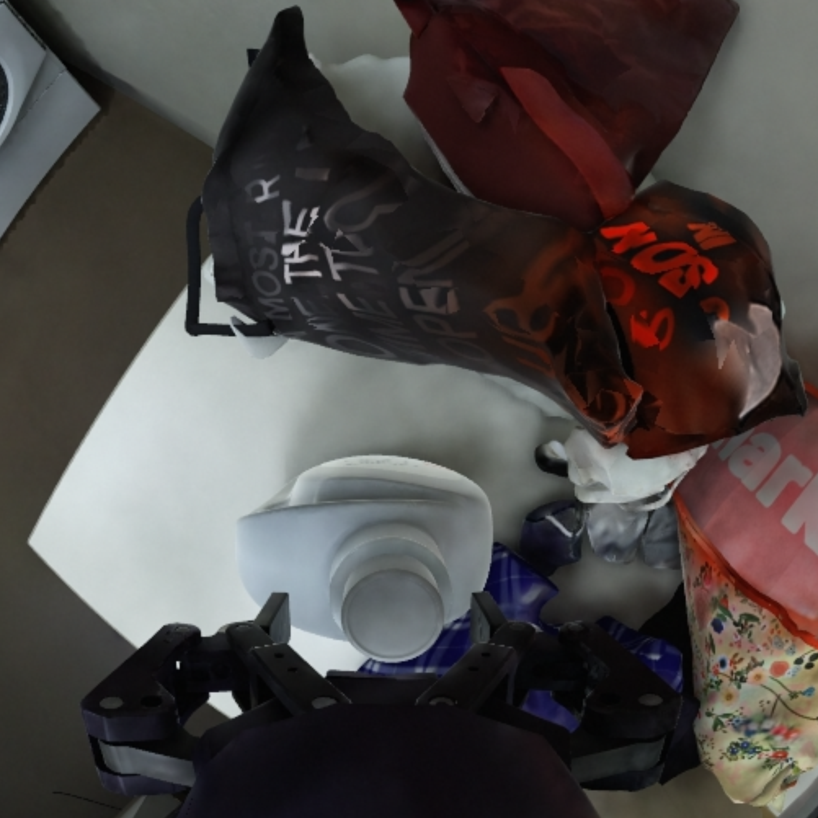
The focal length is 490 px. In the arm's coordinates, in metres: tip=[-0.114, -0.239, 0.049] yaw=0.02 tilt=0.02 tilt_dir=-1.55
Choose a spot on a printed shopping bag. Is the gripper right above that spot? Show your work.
Printed shopping bag: pixel (307, 244)
Spot straight below the gripper: (379, 596)
Offset right in the image ≈ -0.040 m
Offset up in the image ≈ 0.179 m
Image right, in the arm's axes = (cos(yaw), sin(yaw)) = (cos(0.02), sin(0.02)) = (1.000, 0.020)
Image up, in the arm's axes = (-sin(yaw), cos(yaw)) = (-0.020, 1.000)
Move = offset right × image right + offset up × image up = -0.040 × (1.000, 0.020) + 0.179 × (-0.020, 1.000) = (-0.044, 0.178) m
Goal = tip + move = (-0.114, -0.239) + (-0.044, 0.178) = (-0.158, -0.061) m
Length of the move = √((-0.044)² + 0.178²) = 0.183 m
Lined up (within 0.02 m)? 0.183 ≥ 0.02, so no
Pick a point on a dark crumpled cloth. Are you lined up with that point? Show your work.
Dark crumpled cloth: pixel (549, 528)
Spot straight below the gripper: (379, 596)
Offset right in the image ≈ 0.167 m
Offset up in the image ≈ -0.033 m (as if seen from straight overhead; perspective puts the point's pixel above the landing spot)
Image right, in the arm's axes = (cos(yaw), sin(yaw)) = (cos(0.02), sin(0.02)) = (1.000, 0.020)
Image up, in the arm's axes = (-sin(yaw), cos(yaw)) = (-0.020, 1.000)
Move = offset right × image right + offset up × image up = 0.167 × (1.000, 0.020) + (-0.033) × (-0.020, 1.000) = (0.168, -0.030) m
Goal = tip + move = (-0.114, -0.239) + (0.168, -0.030) = (0.054, -0.269) m
Length of the move = √(0.168² + (-0.030)²) = 0.171 m
Lined up (within 0.02 m)? 0.171 ≥ 0.02, so no
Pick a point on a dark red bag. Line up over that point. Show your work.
Dark red bag: pixel (555, 15)
Spot straight below the gripper: (379, 596)
Offset right in the image ≈ 0.124 m
Offset up in the image ≈ 0.353 m
Image right, in the arm's axes = (cos(yaw), sin(yaw)) = (cos(0.02), sin(0.02)) = (1.000, 0.020)
Image up, in the arm's axes = (-sin(yaw), cos(yaw)) = (-0.020, 1.000)
Move = offset right × image right + offset up × image up = 0.124 × (1.000, 0.020) + 0.353 × (-0.020, 1.000) = (0.117, 0.355) m
Goal = tip + move = (-0.114, -0.239) + (0.117, 0.355) = (0.003, 0.116) m
Length of the move = √(0.117² + 0.355²) = 0.374 m
Lined up already (within 0.02 m)? 0.374 ≥ 0.02, so no
